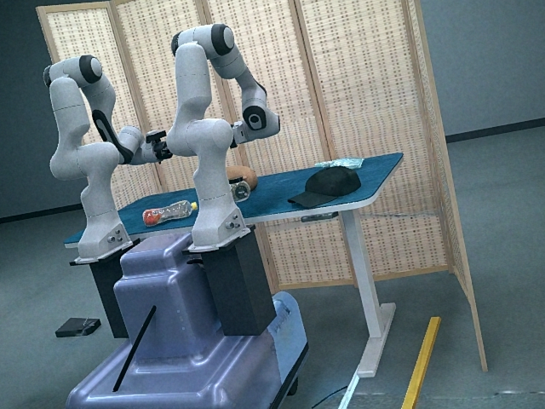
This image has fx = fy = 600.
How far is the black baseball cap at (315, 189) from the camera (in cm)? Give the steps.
Actual size ≈ 27.4 cm
Opposite edges: (287, 201), (356, 173)
Apparent size = √((356 - 287)² + (201 - 173)²) = 74 px
Depth = focal length × actual size / apparent size = 600 × 27.4 / 74 = 222.2 cm
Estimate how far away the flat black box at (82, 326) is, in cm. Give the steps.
Actual size ≈ 25.9 cm
Opposite edges: (58, 328), (99, 325)
Apparent size = √((99 - 58)² + (328 - 325)²) = 41 px
Depth = focal length × actual size / apparent size = 600 × 25.9 / 41 = 379.0 cm
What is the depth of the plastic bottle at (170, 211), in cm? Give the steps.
Actual size ≈ 20.4 cm
Opposite edges: (143, 219), (192, 206)
Apparent size = √((192 - 143)² + (219 - 206)²) = 51 px
Depth = focal length × actual size / apparent size = 600 × 20.4 / 51 = 240.0 cm
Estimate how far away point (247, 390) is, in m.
1.86
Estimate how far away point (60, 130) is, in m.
2.12
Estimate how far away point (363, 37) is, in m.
2.86
